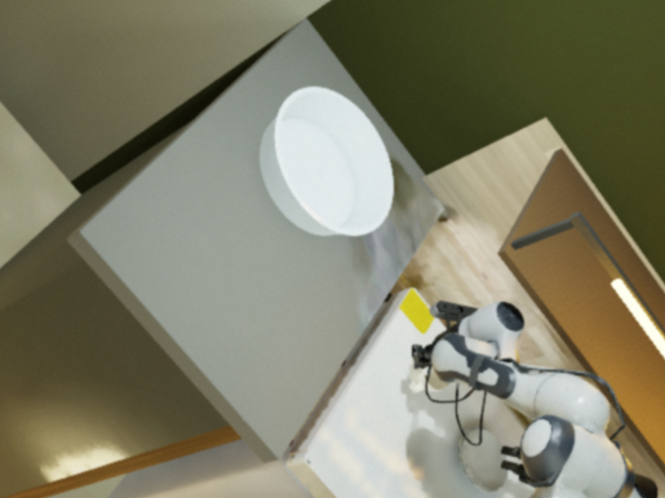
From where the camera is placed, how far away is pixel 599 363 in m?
2.11

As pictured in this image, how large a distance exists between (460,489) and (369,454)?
11.83 inches

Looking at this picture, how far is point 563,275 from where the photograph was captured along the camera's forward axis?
2.12 m

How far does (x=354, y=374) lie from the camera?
7.919ft

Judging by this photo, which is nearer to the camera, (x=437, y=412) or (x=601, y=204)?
(x=601, y=204)

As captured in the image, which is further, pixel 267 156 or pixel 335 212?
pixel 335 212

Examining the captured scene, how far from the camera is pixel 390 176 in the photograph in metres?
2.24

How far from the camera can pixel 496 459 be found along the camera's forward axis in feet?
8.59

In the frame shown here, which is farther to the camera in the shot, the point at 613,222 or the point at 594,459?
the point at 613,222

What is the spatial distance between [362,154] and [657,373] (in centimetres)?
78.8

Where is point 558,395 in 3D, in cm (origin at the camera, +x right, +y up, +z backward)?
(39.8, -25.8, -185.8)

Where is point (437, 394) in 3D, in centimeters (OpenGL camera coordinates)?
(25.6, -35.6, -258.4)

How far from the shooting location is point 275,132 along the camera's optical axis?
204.4 cm

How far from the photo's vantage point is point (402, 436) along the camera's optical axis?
245.7 cm

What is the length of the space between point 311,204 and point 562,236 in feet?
1.71

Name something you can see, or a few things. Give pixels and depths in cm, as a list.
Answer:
- white basin (322,169): 224.3 cm

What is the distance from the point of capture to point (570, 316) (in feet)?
6.86

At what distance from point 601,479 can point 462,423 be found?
865mm
